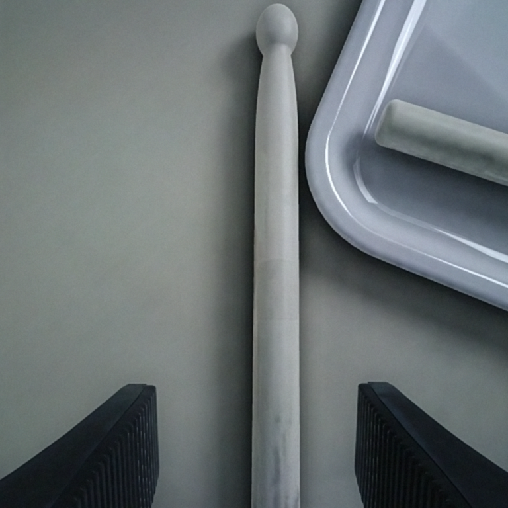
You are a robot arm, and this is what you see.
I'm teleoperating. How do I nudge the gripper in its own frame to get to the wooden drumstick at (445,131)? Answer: Right: 57 millimeters, up: 62 millimeters and forward: 57 millimeters
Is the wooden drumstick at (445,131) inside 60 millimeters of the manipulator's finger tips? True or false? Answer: False
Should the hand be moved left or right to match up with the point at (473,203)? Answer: Right
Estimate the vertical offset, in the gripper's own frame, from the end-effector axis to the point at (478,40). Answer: Up: 93 millimeters
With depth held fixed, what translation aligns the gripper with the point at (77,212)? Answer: Left: 60 millimeters and up: 35 millimeters
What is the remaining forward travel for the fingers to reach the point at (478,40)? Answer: About 90 millimeters
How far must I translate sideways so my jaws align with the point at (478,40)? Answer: Right: 79 millimeters
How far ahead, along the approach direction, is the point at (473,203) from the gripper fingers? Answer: About 67 millimeters
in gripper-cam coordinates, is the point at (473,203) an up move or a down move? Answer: Up
